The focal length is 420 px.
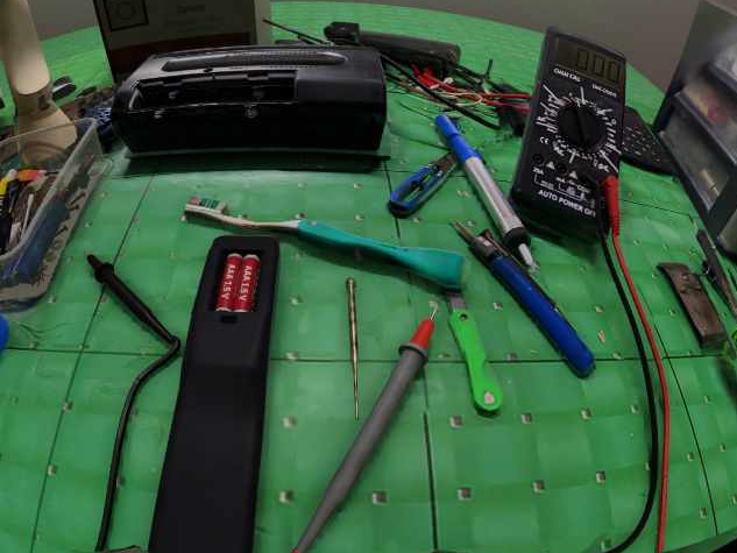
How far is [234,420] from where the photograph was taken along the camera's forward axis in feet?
0.578

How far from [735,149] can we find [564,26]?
2.393 feet

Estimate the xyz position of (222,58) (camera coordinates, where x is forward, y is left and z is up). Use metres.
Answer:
(0.315, 0.118, 0.195)

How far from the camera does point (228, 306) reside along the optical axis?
21.4 cm

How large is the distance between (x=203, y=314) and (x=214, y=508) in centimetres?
10.0

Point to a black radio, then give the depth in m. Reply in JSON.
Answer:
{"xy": [228, 104], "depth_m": 0.294}

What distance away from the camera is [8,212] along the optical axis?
23.6cm

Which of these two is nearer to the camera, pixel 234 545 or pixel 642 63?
pixel 234 545

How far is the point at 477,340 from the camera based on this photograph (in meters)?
0.233

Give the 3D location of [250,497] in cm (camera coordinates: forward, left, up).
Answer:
(15.4, 4.8, -9.4)

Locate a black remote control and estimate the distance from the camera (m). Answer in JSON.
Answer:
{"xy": [193, 517], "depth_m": 0.142}

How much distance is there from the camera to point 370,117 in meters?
0.312

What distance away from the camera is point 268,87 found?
0.323 m

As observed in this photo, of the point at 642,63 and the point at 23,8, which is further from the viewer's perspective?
the point at 642,63

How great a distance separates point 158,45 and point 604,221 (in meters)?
0.527

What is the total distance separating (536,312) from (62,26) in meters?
1.216

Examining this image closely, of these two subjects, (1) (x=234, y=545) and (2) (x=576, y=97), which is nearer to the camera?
(1) (x=234, y=545)

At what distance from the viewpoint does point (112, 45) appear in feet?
1.354

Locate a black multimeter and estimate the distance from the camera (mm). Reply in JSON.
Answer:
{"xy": [592, 99], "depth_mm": 303}

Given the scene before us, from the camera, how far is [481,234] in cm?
29.3
